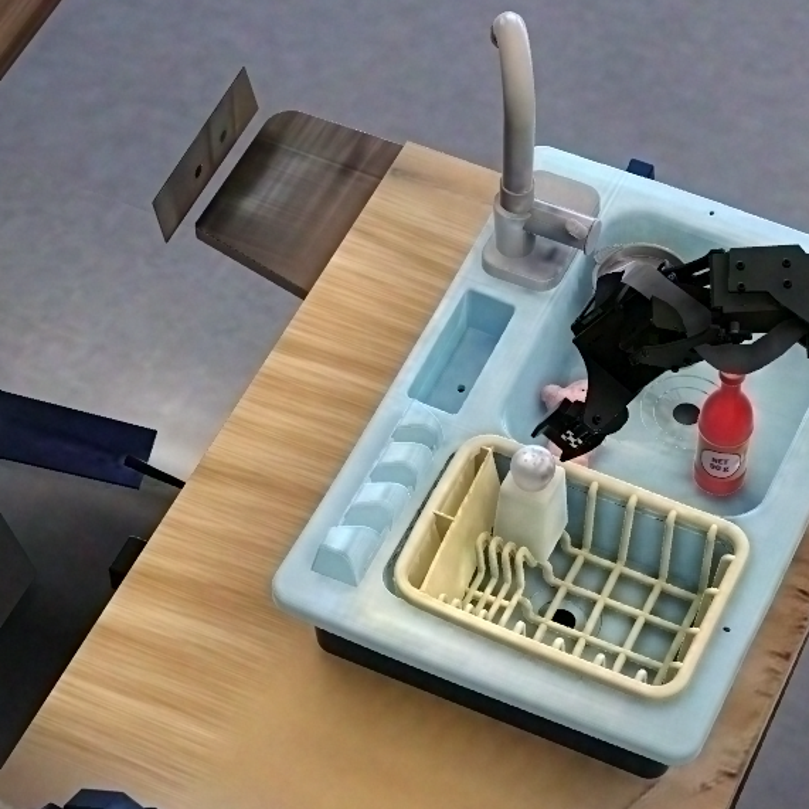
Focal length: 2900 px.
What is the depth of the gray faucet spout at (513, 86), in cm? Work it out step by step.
True size ≈ 12.7 cm
Edges: (509, 11), (520, 213)
Size in pixels = sqrt((520 - 509)^2 + (213 - 11)^2) = 202 px
Depth = focal length * true size / size in pixels = 2900 * 12.7 / 202 = 182.3 cm
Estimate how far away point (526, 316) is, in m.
1.809
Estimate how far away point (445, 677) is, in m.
1.652
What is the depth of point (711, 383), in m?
1.852
